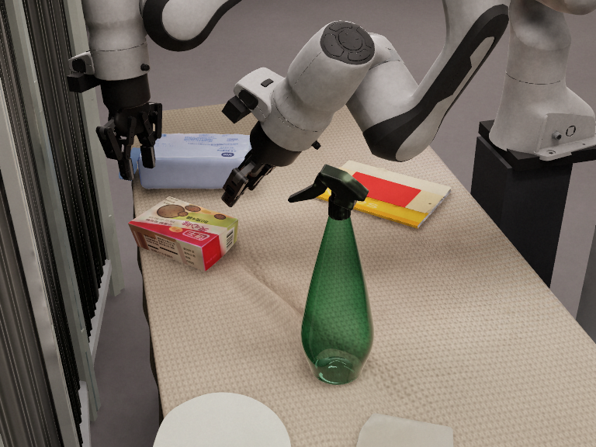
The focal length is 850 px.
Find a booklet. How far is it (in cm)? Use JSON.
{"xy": [379, 209], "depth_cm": 148.5}
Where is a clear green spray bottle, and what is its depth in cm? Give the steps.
Pixel: (341, 357)
Edge pixels: (305, 300), (369, 300)
Span in the image = 369 − 305 = 64 px
True span ≈ 8.1 cm
Distance = focal length × true span / span in the image = 850 × 8.1 / 64 = 107.6 cm
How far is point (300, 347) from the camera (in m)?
1.193
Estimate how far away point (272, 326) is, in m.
1.233
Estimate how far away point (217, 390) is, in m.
1.123
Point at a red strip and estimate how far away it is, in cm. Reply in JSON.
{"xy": [400, 191], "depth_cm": 153.2}
